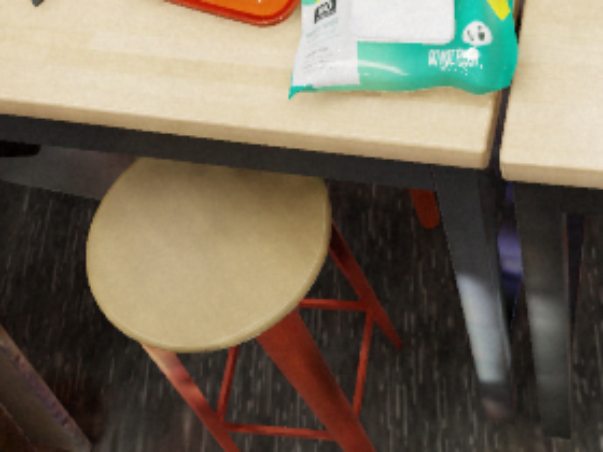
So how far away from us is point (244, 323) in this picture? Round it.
1.3 m
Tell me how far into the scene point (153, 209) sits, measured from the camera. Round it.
1.4 m
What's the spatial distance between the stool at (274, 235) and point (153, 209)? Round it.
0.2 m
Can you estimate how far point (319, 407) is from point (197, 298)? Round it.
0.3 m
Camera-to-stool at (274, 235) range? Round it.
1.3 m
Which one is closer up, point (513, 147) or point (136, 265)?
point (513, 147)
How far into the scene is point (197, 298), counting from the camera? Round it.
1.3 m
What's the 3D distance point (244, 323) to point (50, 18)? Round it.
0.4 m
